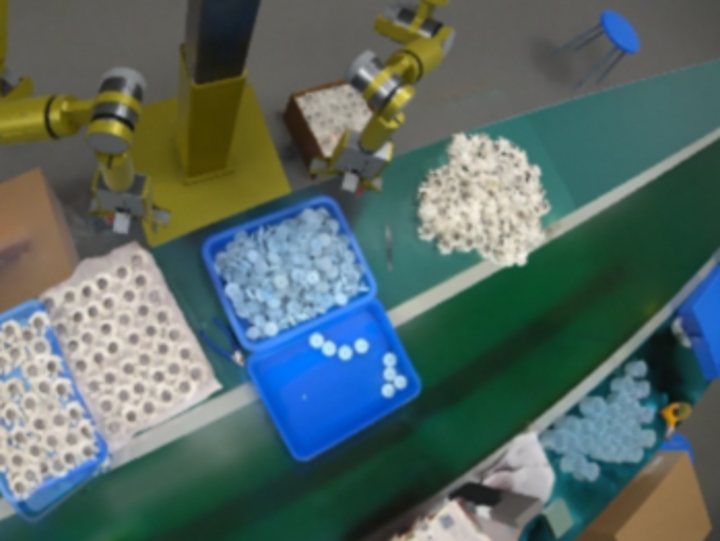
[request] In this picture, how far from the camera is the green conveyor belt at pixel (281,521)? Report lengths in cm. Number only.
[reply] 96.2
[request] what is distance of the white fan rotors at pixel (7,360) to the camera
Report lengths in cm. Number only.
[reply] 78.7
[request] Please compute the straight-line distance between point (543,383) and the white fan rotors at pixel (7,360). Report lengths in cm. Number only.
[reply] 126.2
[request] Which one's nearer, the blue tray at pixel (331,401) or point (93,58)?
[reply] blue tray at pixel (331,401)
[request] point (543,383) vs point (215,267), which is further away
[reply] point (543,383)
